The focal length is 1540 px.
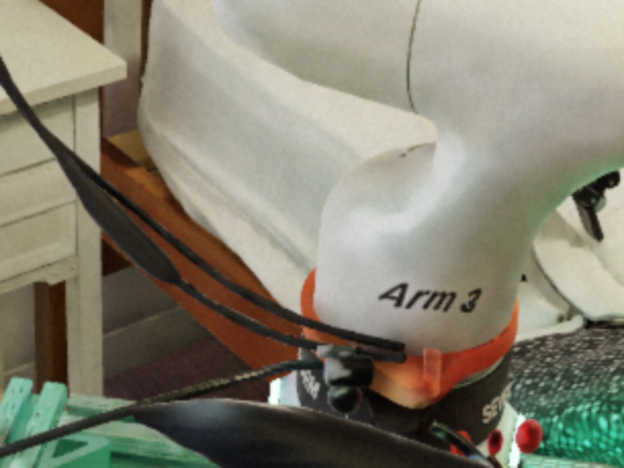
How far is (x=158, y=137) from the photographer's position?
5.516 feet

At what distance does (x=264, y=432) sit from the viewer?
27.40 inches

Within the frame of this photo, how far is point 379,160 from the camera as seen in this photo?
0.815 m

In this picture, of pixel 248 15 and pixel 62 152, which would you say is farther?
pixel 62 152

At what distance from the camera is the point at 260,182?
60.37 inches

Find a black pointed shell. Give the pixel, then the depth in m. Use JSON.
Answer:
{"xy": [303, 462], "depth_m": 0.689}

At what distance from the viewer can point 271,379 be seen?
62.35 inches

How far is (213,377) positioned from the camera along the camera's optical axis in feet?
7.316

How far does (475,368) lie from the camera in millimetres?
813

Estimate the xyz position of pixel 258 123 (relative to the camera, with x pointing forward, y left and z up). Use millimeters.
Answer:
(1520, 52, 109)

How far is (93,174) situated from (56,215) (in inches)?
32.06

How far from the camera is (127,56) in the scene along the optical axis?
196.0 cm

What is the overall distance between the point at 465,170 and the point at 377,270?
79 millimetres

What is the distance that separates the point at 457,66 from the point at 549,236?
524 mm

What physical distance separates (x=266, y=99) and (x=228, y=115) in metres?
0.074

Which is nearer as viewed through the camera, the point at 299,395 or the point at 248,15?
the point at 248,15

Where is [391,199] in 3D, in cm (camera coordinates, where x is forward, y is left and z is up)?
(77.7, -4.0, 1.7)
